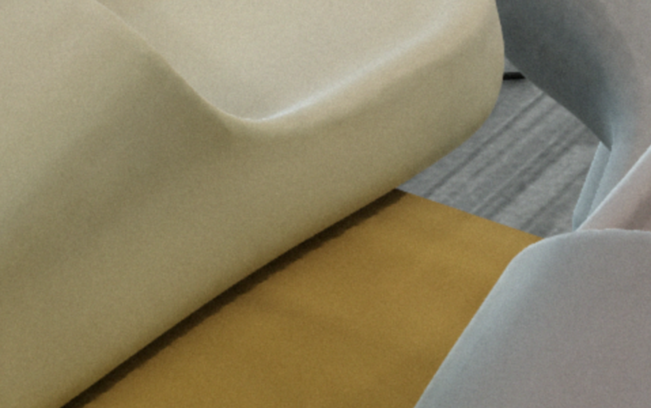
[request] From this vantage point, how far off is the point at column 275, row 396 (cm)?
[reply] 60.9
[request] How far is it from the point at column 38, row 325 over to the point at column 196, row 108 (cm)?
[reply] 5.7
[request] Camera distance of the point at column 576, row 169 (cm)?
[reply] 227.9
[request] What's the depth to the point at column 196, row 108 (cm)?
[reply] 60.5
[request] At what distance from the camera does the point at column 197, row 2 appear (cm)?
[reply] 69.1
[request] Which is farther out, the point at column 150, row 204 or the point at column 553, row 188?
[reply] point at column 553, row 188
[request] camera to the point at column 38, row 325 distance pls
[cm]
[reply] 58.7
